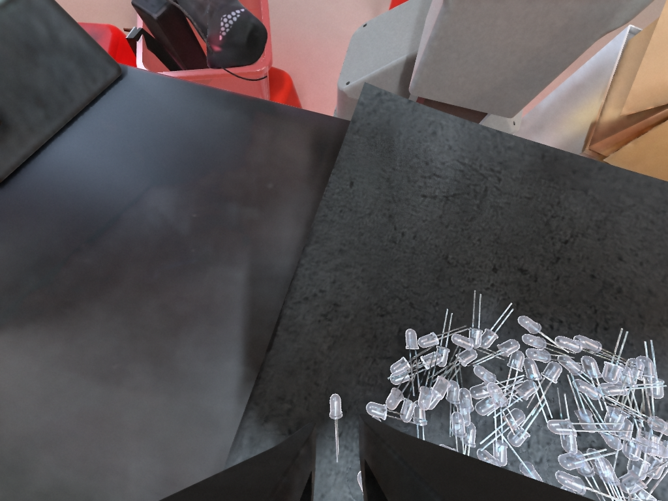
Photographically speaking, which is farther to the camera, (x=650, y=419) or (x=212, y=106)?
(x=212, y=106)

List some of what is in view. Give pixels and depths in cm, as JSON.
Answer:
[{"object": "clear led", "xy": [334, 399], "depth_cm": 9.7}]

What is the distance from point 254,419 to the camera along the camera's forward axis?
0.321ft

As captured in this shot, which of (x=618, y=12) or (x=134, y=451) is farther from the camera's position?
(x=618, y=12)

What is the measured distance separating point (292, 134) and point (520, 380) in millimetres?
176

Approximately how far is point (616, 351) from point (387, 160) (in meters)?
0.142

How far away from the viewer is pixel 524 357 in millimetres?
106

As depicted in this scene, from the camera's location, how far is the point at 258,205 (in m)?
0.127

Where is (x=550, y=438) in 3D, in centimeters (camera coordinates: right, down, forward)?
(9.9, 8.6, 10.1)

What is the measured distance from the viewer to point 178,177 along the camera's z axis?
0.425 feet

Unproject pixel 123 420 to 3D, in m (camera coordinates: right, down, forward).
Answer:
(-0.104, 0.084, 0.110)

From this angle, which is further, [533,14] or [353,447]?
[533,14]

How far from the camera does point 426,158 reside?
0.118 metres

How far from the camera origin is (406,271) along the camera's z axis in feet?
0.369

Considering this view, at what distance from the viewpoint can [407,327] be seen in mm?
108

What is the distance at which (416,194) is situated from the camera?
0.384 ft

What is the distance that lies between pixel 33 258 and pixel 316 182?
0.529 ft

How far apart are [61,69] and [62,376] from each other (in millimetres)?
159
